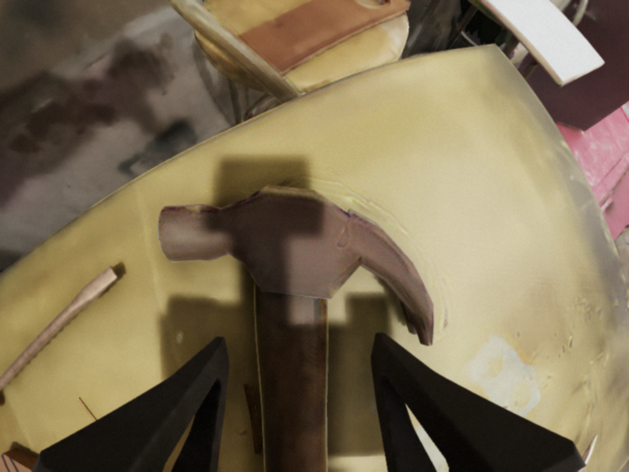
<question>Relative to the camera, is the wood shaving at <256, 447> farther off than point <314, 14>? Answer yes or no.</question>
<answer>no</answer>
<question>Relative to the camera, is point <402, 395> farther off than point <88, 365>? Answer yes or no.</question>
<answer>no</answer>
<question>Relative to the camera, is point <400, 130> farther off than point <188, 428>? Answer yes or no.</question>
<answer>yes</answer>
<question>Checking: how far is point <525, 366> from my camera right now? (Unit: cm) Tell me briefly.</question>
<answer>Somewhere near 13.1 cm.</answer>
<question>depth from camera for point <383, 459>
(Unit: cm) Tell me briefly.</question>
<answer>12.1 cm from the camera.</answer>
